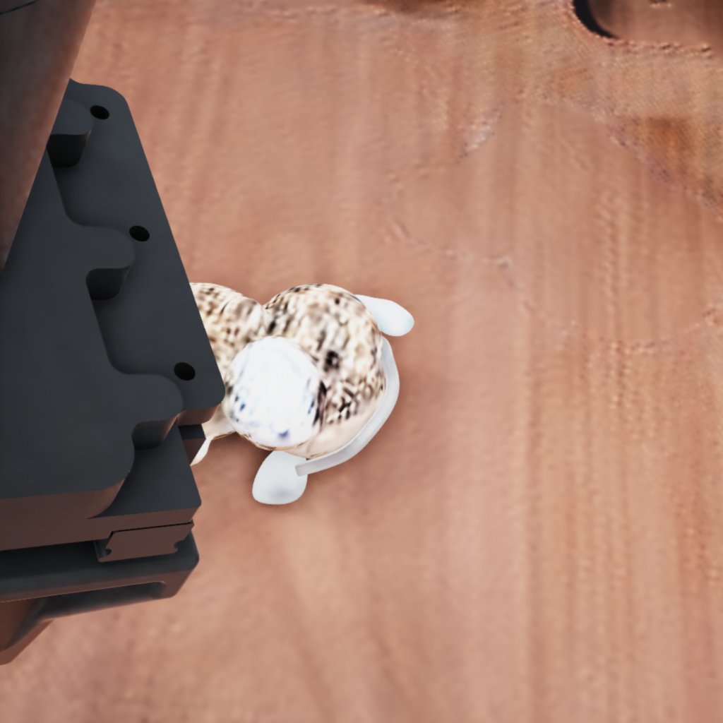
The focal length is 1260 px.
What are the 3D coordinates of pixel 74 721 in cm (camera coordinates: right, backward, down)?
(-5.5, -24.1, 6.9)

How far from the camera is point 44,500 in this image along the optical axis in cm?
11.7

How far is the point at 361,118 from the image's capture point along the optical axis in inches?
12.61

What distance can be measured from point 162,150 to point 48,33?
0.732ft

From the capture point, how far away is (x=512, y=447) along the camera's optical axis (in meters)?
0.276

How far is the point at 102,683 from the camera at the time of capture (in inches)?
9.66

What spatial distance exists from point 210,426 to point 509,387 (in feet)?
0.229

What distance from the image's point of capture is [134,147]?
158 millimetres

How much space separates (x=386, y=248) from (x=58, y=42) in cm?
20.7

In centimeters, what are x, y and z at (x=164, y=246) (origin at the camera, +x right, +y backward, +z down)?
(-2.3, -15.0, -1.4)

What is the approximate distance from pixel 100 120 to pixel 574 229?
17.0 centimetres

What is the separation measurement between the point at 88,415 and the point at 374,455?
0.501 feet

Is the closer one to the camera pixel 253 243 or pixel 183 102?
pixel 253 243

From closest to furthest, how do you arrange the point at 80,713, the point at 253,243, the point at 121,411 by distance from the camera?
1. the point at 121,411
2. the point at 80,713
3. the point at 253,243

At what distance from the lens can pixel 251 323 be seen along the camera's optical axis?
251 millimetres

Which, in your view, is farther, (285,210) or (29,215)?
(285,210)

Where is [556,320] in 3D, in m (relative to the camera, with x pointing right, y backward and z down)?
(0.045, -0.293, -0.010)

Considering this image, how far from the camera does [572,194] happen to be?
0.311 meters

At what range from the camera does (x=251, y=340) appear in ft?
0.823

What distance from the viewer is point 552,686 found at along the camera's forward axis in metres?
0.249

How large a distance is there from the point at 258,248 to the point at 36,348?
0.573 ft

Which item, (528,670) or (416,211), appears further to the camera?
(416,211)

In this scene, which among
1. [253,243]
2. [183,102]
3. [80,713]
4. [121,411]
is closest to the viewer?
[121,411]
